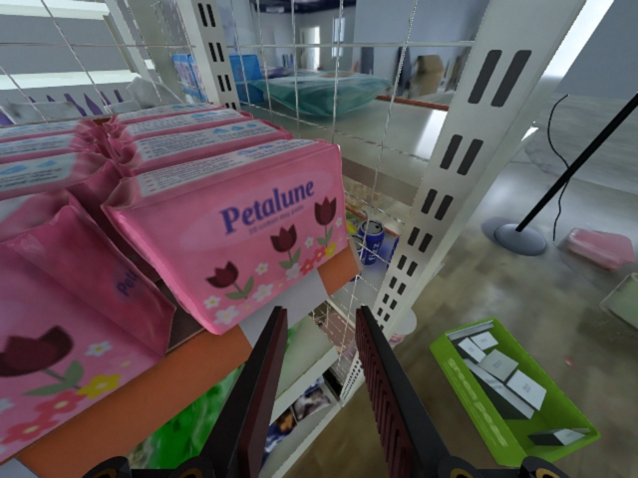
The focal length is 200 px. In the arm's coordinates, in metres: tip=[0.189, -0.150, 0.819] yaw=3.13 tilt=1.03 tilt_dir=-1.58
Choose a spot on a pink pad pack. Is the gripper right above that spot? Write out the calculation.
Pink pad pack: pixel (264, 228)
Going straight down, the gripper lands at: (319, 422)
Gap right in the image: about -0.034 m
Gap up in the image: about 0.038 m
Image right, in the arm's axes = (cos(yaw), sin(yaw)) = (cos(3.13), sin(3.13)) = (-1.000, 0.012)
Image up, in the arm's axes = (-sin(yaw), cos(yaw)) = (-0.012, -1.000)
Move = gap right * image right + gap up * image up = -0.034 * (-1.000, 0.012) + 0.038 * (-0.012, -1.000) = (0.034, -0.038) m
Goal = tip + move = (0.189, -0.150) + (0.034, -0.038) = (0.223, -0.188) m
Length of the move = sqrt(0.034^2 + (-0.038)^2) = 0.051 m
Lined up (within 0.02 m)? 0.051 >= 0.02, so no
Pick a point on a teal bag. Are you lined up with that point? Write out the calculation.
Teal bag: pixel (359, 92)
Going straight down, the gripper lands at: (319, 422)
Gap right in the image: about 0.053 m
Gap up in the image: about 0.283 m
Image right, in the arm's axes = (cos(yaw), sin(yaw)) = (cos(3.13), sin(3.13)) = (-1.000, 0.012)
Image up, in the arm's axes = (-sin(yaw), cos(yaw)) = (-0.012, -1.000)
Move = gap right * image right + gap up * image up = 0.053 * (-1.000, 0.012) + 0.283 * (-0.012, -1.000) = (-0.056, -0.282) m
Goal = tip + move = (0.189, -0.150) + (-0.056, -0.282) = (0.133, -0.432) m
Length of the move = sqrt((-0.056)^2 + (-0.282)^2) = 0.288 m
Lined up (within 0.02 m)? 0.288 >= 0.02, so no
